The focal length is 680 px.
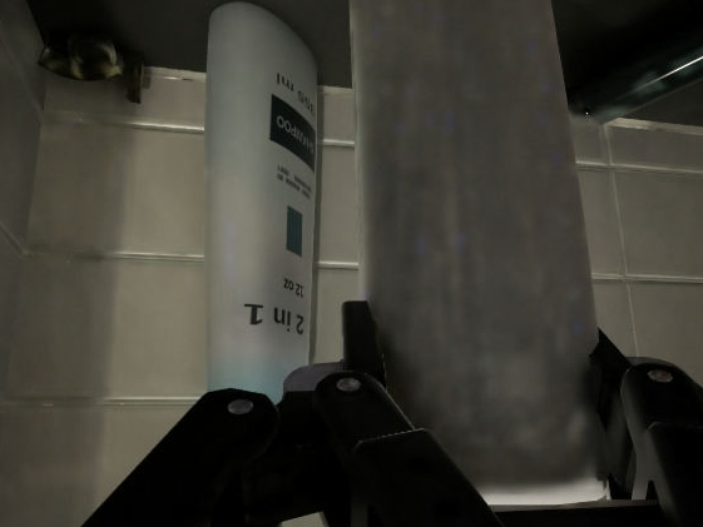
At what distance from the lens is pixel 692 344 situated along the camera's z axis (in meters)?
0.411

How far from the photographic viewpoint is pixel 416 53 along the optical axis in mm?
153

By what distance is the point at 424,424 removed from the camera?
12.9 cm

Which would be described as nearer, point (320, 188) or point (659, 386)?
point (659, 386)

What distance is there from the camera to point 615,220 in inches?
16.79

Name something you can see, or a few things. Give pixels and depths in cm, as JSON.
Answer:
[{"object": "white bottle", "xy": [238, 143], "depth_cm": 30.8}]

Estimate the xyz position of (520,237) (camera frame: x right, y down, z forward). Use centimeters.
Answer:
(3.5, -0.5, 13.8)

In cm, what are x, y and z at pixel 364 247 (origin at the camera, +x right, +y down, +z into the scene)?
(0.3, -0.4, 16.7)

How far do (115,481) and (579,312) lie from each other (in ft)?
0.857

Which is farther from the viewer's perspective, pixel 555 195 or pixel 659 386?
pixel 555 195

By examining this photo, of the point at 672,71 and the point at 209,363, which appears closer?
the point at 209,363

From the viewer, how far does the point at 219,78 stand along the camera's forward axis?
31.8 centimetres

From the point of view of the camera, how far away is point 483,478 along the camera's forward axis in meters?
0.123

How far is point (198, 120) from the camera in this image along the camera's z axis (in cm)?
38.4

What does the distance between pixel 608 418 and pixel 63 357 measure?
0.278m

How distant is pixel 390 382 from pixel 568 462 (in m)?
0.037

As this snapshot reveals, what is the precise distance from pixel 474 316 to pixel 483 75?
0.055 m

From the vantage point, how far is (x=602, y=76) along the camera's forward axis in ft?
1.227
